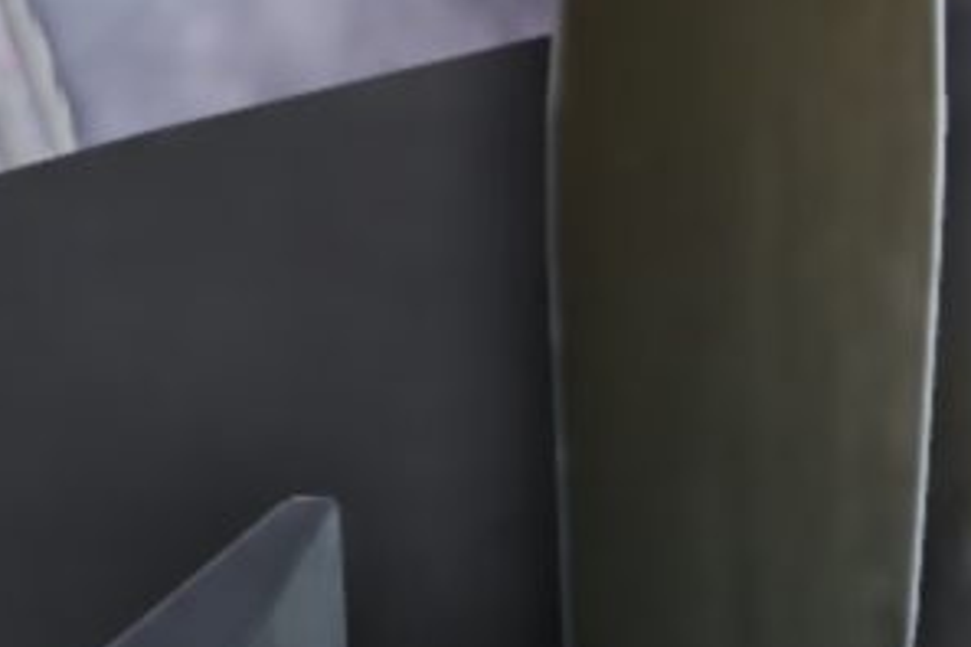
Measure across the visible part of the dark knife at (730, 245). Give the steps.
Actual size ≈ 2.6 cm
Edges: (545, 245), (940, 245)
Size in pixels = 940 - 545 = 395 px
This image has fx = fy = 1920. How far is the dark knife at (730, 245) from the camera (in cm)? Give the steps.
Depth = focal length · actual size / size in pixels = 1920 · 2.6 / 395 = 12.6 cm
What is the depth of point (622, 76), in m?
0.12
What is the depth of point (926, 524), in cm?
13.5
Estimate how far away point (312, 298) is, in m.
0.14
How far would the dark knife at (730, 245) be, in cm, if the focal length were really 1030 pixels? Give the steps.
Depth = focal length · actual size / size in pixels = 1030 · 2.6 / 395 = 6.8 cm
